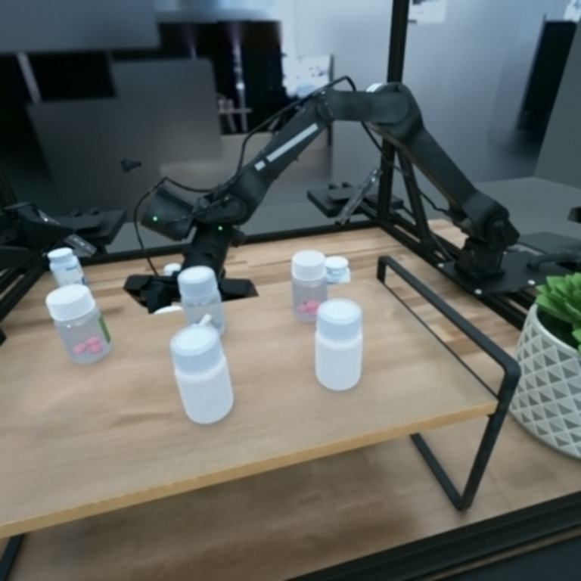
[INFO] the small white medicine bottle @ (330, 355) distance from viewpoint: 0.239 meters
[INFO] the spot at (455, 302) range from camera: 0.614 meters
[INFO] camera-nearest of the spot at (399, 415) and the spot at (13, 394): The spot at (399, 415)
